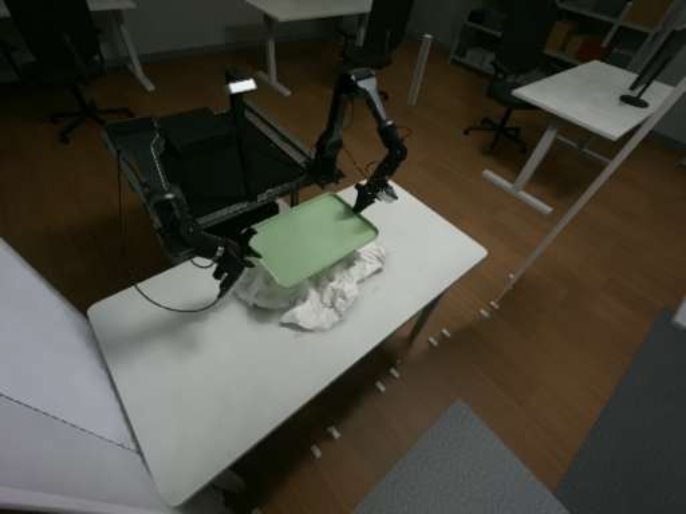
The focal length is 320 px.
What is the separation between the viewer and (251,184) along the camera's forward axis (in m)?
1.164

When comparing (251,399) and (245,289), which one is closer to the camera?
(251,399)

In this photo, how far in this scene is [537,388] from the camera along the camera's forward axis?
1.637m

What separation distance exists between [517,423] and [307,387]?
4.127ft

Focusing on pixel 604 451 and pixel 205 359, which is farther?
pixel 604 451

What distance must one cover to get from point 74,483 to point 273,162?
1.227 metres

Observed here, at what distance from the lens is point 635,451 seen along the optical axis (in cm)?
148.1

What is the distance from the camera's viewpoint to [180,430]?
2.380ft

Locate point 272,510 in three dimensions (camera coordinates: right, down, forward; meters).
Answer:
(-0.273, 0.986, 1.227)

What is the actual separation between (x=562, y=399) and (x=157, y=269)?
7.675 feet

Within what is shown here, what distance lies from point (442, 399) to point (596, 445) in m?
0.727

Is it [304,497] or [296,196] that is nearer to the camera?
[304,497]

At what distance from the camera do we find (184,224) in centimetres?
65.7

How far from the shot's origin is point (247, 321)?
2.999 feet

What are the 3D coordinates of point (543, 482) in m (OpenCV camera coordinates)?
(0.869, 0.980, 1.371)

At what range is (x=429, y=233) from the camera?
1223 mm

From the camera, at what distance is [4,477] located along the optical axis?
0.280 metres

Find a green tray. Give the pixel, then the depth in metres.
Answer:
(296, 245), 0.959 metres
